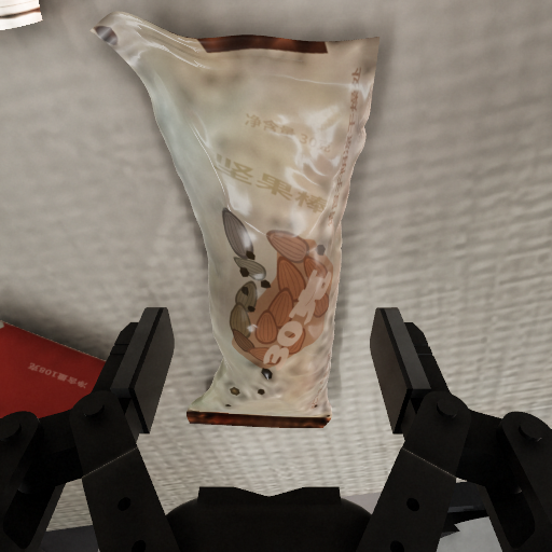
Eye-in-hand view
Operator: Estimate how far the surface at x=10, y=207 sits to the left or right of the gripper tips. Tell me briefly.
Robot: It comes to 106mm to the left.
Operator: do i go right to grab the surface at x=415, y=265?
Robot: yes
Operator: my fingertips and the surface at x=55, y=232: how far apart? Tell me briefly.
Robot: Around 100mm, I'd say.
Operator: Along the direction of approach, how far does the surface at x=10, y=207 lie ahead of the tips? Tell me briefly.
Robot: 35mm from the fingertips.
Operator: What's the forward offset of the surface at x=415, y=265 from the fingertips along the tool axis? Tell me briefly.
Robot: Roughly 35mm ahead of the tips.
